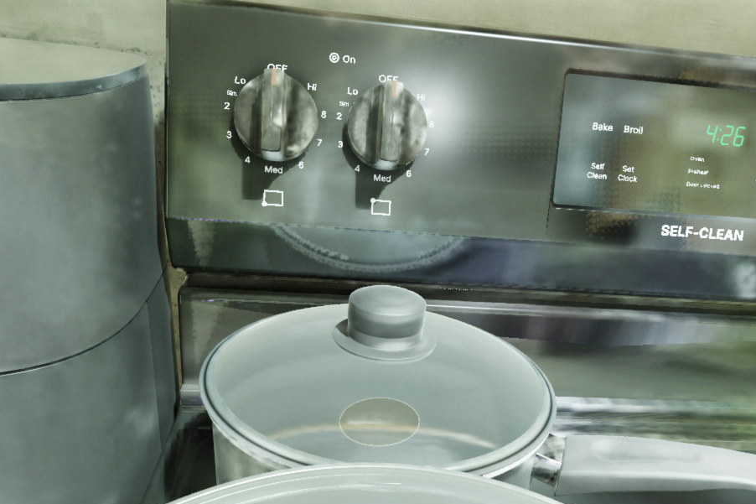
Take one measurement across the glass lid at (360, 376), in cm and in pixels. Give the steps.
Real size ≈ 19.2 cm
Endpoints: (200, 370), (551, 385)
Size in the image = √((551 − 200)² + (385 − 370)²) = 351 px
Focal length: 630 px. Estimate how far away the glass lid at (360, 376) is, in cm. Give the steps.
Depth = focal length × real size / size in the image = 630 × 19.2 / 351 = 34.5 cm
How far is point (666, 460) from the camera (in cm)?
31.2
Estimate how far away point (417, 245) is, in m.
0.44
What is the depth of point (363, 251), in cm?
44.3
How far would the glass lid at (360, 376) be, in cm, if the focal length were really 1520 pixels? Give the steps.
Depth = focal length × real size / size in the image = 1520 × 19.2 / 351 = 83.1 cm
